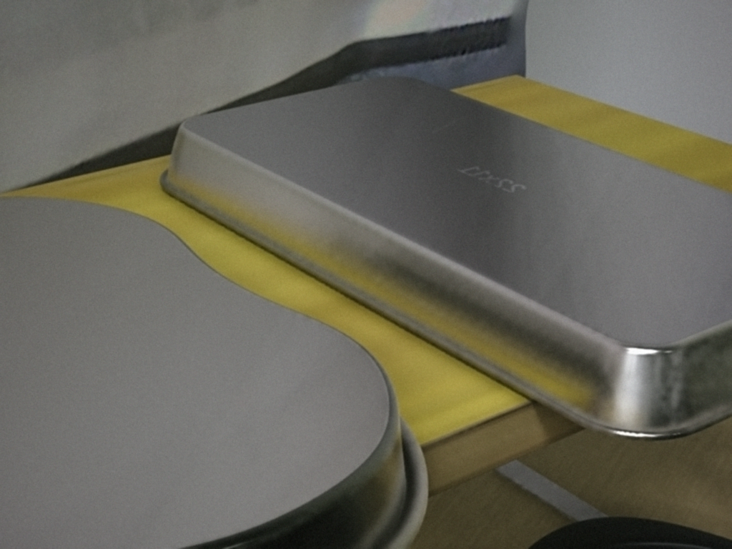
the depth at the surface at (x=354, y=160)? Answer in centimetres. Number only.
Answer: 42.0
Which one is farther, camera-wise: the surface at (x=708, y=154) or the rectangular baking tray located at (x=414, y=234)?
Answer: surface at (x=708, y=154)
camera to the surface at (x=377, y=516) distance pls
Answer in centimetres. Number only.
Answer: 26.8
